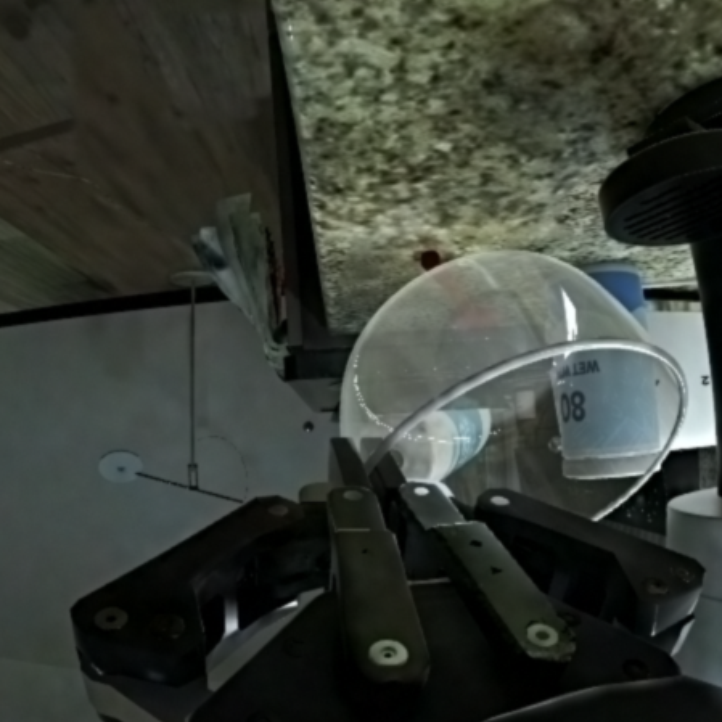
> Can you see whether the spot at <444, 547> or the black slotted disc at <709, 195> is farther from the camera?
The black slotted disc at <709, 195>.
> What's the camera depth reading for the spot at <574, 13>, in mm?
181 mm.
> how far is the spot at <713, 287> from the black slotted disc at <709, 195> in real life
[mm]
81 mm.
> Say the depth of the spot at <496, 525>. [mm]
121 mm.
